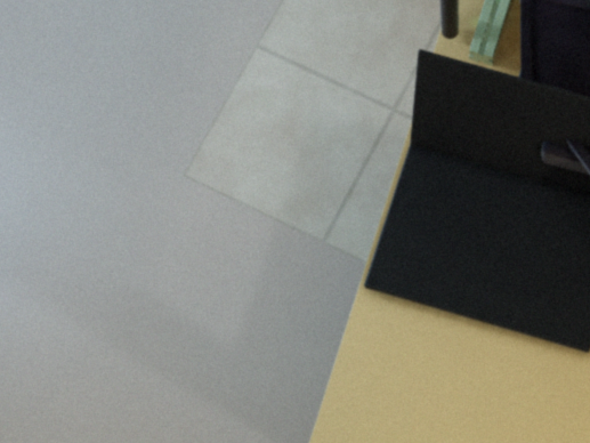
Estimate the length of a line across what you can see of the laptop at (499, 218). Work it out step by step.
Physical size ≈ 40.0 cm
Opposite edges: (471, 319), (538, 82)
Size in the image = √((538 - 471)² + (319 - 82)²) = 246 px
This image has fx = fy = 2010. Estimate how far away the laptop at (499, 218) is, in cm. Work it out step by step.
Distance from the camera = focal length · physical size / size in the image = 2010 · 40.0 / 246 = 326.8 cm
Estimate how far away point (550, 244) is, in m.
3.19
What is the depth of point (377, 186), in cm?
398.7
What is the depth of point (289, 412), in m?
3.86
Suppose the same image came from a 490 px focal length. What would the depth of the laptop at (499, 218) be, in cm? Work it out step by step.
Distance from the camera = focal length · physical size / size in the image = 490 · 40.0 / 246 = 79.7 cm
